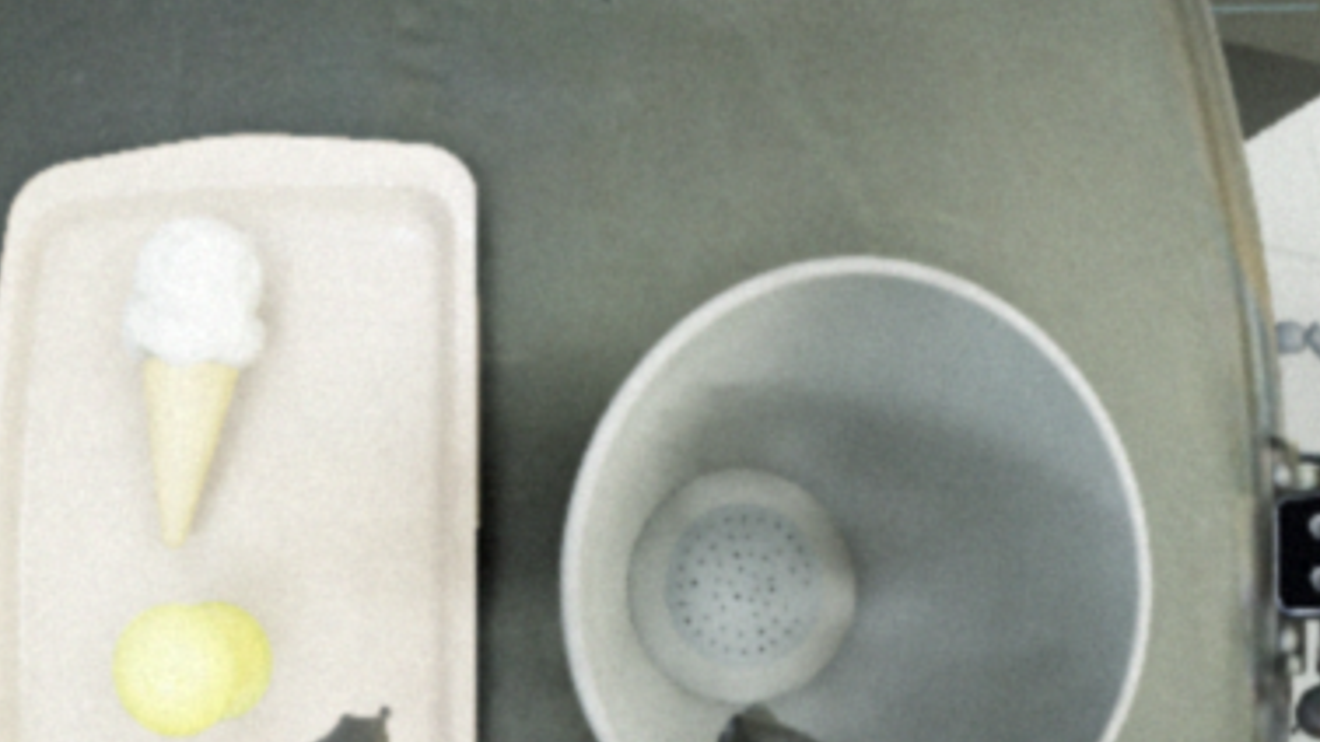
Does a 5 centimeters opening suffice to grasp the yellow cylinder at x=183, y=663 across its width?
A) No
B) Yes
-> B) Yes
